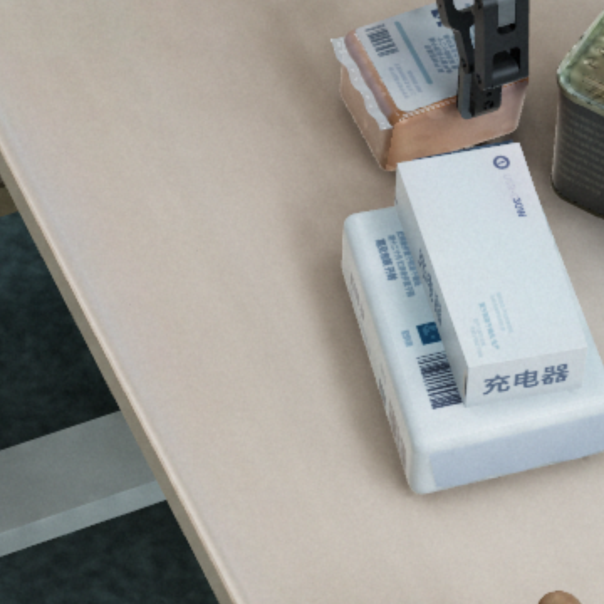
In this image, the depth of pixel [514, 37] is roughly 1.77 m.
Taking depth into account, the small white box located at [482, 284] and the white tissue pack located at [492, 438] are 0.07 m apart.
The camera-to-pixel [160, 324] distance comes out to 1.82 m.
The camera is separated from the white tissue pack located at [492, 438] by 1.73 m.
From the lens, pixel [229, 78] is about 1.92 m away.
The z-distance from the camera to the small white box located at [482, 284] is 1.74 m.
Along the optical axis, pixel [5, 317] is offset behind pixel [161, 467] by 1.01 m.
